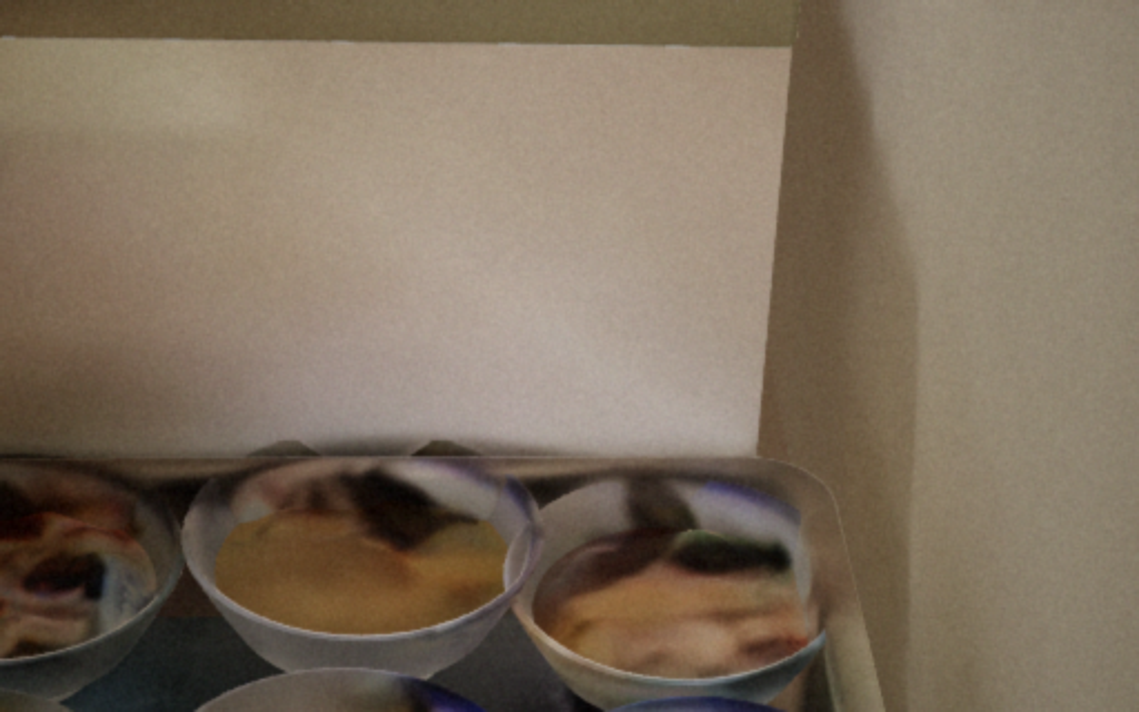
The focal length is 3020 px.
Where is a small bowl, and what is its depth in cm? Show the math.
Pixel: (394, 584)
Edges: (198, 581), (531, 576)
Size in the image = sqrt((531 - 198)**2 + (581 - 576)**2) = 333 px
Physical size ~ 11.9 cm
Distance = focal length * physical size / size in the image = 3020 * 11.9 / 333 = 107.9 cm
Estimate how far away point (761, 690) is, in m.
1.060
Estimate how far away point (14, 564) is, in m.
1.104
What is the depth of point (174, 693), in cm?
110.7
